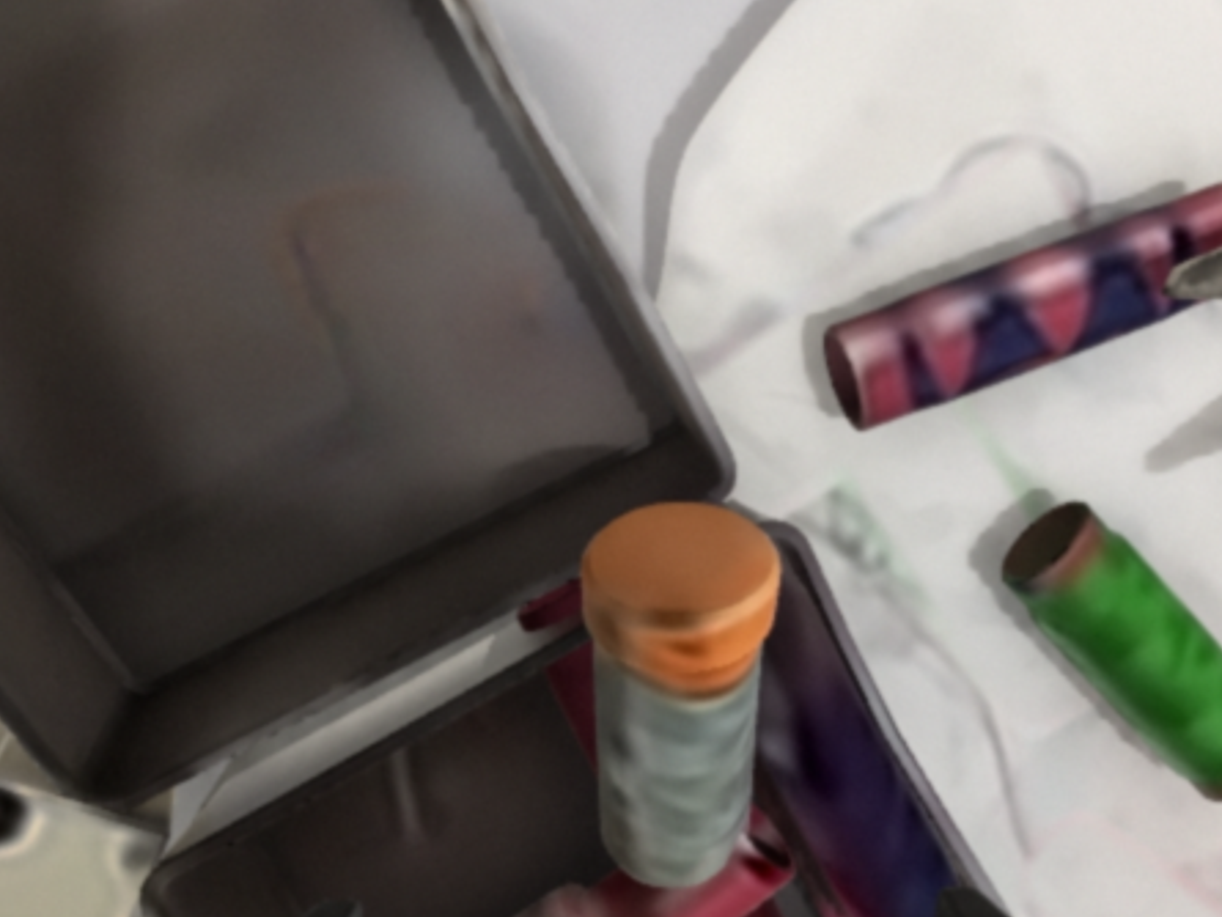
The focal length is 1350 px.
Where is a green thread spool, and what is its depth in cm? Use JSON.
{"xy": [1151, 652], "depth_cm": 18.2}
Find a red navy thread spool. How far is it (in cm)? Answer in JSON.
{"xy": [1047, 328], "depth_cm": 17.1}
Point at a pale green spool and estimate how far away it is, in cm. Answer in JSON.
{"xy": [693, 602], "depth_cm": 13.1}
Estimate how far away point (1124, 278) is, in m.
0.171
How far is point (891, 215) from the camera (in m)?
0.177
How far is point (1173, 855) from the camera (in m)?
0.210
